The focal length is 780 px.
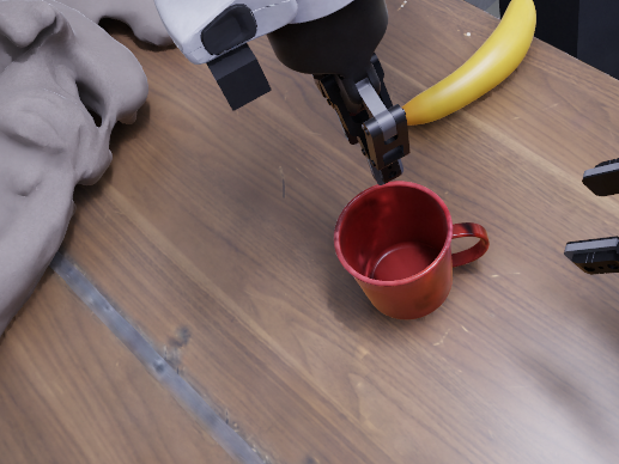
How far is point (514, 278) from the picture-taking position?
25.41 inches

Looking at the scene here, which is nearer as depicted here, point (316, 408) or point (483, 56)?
point (316, 408)

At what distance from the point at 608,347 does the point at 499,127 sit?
0.756 ft

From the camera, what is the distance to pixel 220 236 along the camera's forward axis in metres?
0.743

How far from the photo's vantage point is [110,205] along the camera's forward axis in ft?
2.617

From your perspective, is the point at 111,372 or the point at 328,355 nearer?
the point at 328,355

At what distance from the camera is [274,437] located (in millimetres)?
632

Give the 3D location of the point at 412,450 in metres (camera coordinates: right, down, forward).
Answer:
(0.079, 0.167, 0.598)

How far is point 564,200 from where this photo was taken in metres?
0.668

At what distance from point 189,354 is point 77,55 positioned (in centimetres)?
31.8

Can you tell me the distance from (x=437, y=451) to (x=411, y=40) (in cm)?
42.1

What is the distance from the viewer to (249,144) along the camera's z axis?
79.0 centimetres

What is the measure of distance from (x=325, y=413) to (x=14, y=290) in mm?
311

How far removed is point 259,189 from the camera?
759 millimetres

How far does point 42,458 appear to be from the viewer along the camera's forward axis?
677 mm

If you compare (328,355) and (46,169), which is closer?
(328,355)

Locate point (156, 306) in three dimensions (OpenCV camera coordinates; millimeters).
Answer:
(-140, 69, 723)
